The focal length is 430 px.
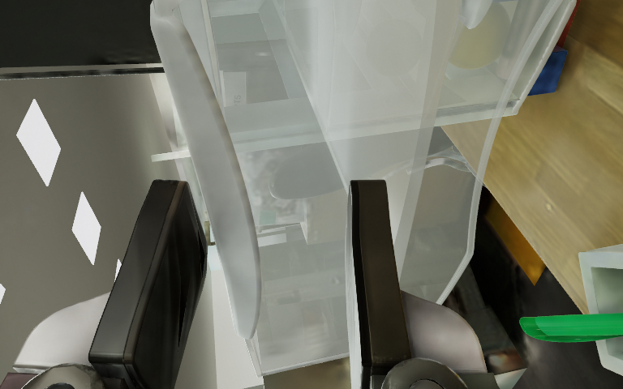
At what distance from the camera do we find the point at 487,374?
0.203 feet

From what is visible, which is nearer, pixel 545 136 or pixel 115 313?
pixel 115 313

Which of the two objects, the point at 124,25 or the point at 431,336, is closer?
the point at 431,336

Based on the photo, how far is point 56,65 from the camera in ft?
4.161

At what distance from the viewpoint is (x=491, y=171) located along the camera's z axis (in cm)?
50.2

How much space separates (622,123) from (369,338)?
1.148ft

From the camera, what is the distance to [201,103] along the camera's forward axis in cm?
6.5

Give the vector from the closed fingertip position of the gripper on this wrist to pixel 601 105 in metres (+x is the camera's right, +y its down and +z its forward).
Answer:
(0.233, -0.074, 0.244)

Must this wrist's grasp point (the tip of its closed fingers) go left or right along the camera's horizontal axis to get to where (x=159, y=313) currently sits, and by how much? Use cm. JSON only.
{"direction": "left", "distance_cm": 1.7}

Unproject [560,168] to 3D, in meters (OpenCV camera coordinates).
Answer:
(0.226, -0.024, 0.392)

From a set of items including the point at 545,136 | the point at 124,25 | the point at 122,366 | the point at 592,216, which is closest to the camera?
the point at 122,366

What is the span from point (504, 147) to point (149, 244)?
18.36 inches

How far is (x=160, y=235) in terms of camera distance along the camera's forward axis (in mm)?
75

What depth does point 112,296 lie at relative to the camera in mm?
67

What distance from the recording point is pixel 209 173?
0.244 feet

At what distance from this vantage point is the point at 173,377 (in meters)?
0.076

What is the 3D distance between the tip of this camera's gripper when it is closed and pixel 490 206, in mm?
1995

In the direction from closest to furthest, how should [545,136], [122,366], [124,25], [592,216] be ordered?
[122,366] < [592,216] < [545,136] < [124,25]

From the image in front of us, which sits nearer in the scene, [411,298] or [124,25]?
[411,298]

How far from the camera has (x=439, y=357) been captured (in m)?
0.063

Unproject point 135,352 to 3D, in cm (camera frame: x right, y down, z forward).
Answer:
(-2.5, 2.2, 6.1)

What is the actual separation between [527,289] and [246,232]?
6.299 ft

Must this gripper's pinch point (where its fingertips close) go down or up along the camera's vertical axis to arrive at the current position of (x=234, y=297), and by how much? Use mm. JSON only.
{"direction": "down", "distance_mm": 19}

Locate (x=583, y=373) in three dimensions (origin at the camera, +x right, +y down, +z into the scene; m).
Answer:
(0.944, 0.620, 1.502)

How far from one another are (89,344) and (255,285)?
3.8cm

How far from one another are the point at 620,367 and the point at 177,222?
0.265 meters
